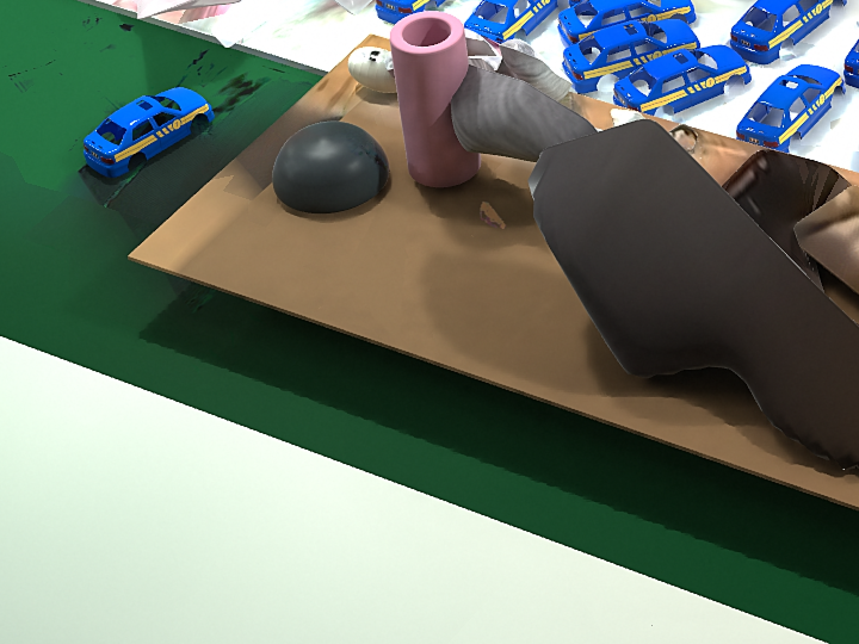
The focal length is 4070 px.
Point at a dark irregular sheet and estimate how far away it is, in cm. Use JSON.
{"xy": [736, 259], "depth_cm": 338.7}
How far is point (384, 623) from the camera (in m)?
3.32
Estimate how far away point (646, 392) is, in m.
3.42
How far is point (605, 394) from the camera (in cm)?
342.1
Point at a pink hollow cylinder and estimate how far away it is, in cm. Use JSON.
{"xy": [421, 94], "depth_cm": 361.3}
